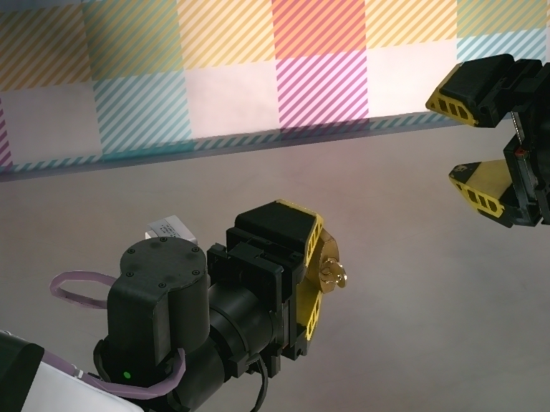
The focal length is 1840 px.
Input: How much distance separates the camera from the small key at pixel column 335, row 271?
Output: About 4.4 feet.
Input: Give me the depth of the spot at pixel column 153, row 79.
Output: About 5.8 feet.
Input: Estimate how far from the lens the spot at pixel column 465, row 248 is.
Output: About 5.4 feet.
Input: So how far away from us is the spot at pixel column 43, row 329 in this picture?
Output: About 5.2 feet.
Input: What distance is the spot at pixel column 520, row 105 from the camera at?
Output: About 4.2 feet.
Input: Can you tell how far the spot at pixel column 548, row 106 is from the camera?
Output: About 4.3 feet.
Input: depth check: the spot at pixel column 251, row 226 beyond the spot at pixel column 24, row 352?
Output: Yes.
